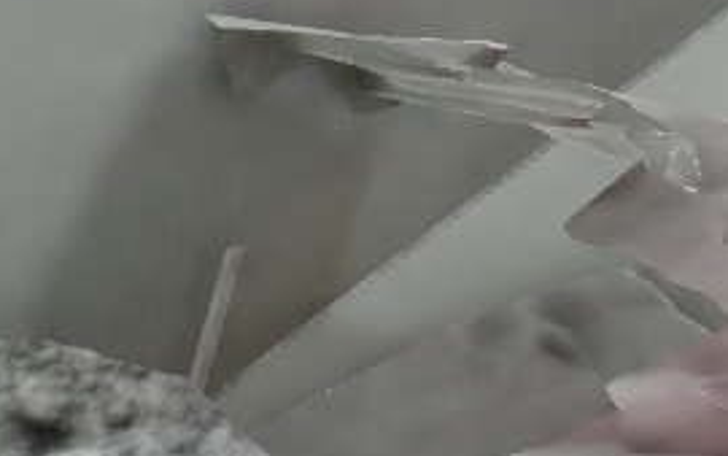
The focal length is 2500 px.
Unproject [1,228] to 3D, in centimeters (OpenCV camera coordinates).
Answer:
(-7.6, 0.0, 52.8)

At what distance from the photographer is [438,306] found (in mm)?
614

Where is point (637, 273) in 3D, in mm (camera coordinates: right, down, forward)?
(67, 11, 614)

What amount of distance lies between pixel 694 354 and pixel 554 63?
21.4 cm

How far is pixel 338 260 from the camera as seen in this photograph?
61.3cm

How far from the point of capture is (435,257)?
62.8 cm

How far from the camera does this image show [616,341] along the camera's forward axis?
0.582 m

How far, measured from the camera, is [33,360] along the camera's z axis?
50.3 cm

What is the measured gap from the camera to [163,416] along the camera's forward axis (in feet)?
1.602

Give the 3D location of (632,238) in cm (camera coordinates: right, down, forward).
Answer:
(4.8, 0.2, 44.9)

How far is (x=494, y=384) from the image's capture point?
0.576m

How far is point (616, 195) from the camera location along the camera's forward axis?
1.473ft

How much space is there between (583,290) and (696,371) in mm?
158

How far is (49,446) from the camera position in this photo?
19.11 inches
